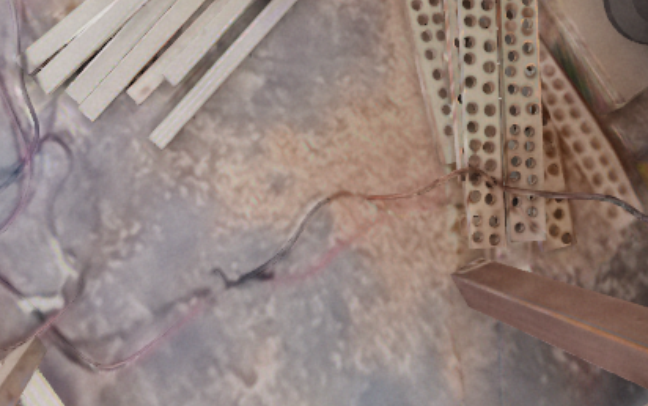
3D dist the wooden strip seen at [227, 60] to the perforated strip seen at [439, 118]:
28.8 centimeters
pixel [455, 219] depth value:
109.6 centimeters
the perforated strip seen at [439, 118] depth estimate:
107.8 centimeters
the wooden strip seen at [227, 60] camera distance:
101.8 centimeters
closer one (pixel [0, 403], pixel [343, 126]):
pixel [0, 403]
